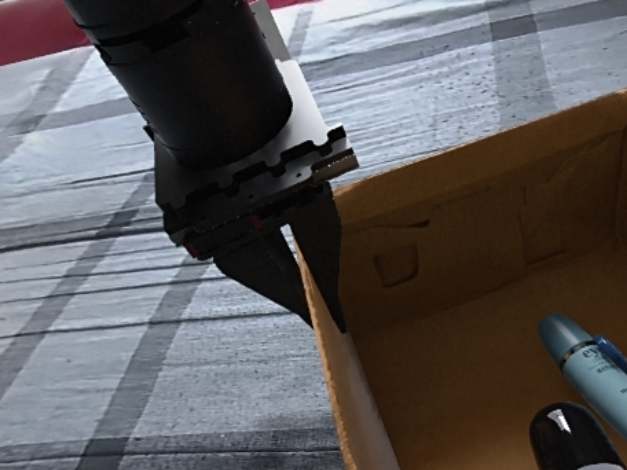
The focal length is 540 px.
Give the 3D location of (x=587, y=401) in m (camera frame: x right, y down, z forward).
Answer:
(0.146, 0.089, 0.269)

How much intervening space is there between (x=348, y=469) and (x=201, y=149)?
13.1 cm

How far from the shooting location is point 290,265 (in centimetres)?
25.9

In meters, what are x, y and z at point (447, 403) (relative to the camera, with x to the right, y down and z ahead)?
(0.079, 0.099, 0.304)

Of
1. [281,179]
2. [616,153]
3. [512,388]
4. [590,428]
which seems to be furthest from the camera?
[616,153]

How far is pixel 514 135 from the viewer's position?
0.312m

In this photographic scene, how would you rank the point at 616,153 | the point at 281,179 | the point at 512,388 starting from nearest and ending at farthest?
the point at 281,179 < the point at 512,388 < the point at 616,153

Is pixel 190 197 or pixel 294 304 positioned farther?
pixel 294 304

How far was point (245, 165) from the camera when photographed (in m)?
0.217

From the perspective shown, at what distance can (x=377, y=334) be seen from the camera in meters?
0.362

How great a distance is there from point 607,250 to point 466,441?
18.1 centimetres

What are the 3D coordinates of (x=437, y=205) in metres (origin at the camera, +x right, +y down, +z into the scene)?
(0.076, -0.018, 0.328)

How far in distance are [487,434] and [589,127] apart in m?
0.191

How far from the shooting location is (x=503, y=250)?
35.3 cm

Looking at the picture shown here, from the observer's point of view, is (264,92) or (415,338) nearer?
(264,92)

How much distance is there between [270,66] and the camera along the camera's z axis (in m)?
0.219

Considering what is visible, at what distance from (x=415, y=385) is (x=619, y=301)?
0.142m

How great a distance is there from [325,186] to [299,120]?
0.030 m

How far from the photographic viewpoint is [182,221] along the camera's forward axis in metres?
0.216

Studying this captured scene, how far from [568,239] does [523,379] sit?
0.112 meters

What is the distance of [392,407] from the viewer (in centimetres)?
31.3

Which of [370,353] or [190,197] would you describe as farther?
[370,353]

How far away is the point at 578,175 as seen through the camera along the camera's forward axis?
33.3 centimetres
